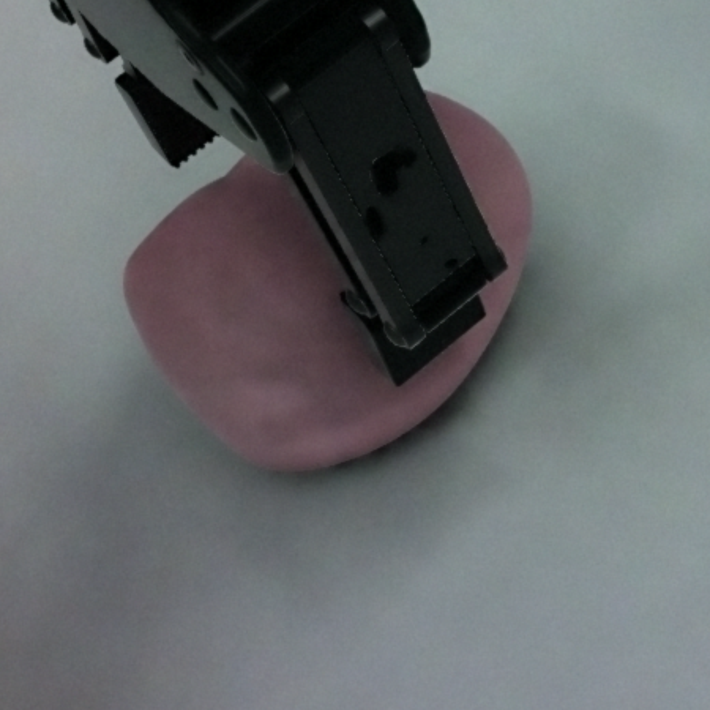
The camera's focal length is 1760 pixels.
How far apart are point column 226, row 570 and point column 180, row 38 in real space, point to point?
[A] 7.8 cm
[B] 5.5 cm
[C] 11.1 cm
[D] 15.8 cm
[C]

point column 373, row 128 vs point column 571, row 35, which is further away
[A] point column 373, row 128
[B] point column 571, row 35
[B]

does point column 180, row 38 exceed 9.5 cm in distance from the camera
[A] Yes
[B] No
[A]

Now determine: point column 310, row 33 or point column 22, row 155, which is farther from the camera?
[A] point column 22, row 155
[B] point column 310, row 33
[A]

Given point column 357, row 10 and point column 226, row 570, return the one closer to the camera.
[A] point column 226, row 570
[B] point column 357, row 10
[B]

Length of the straight line joining point column 373, row 128 and point column 310, row 33?
1.4 cm

Measure how far point column 357, row 10 and point column 22, row 155 are from each other.
[A] 26.6 cm
[B] 13.3 cm
[A]

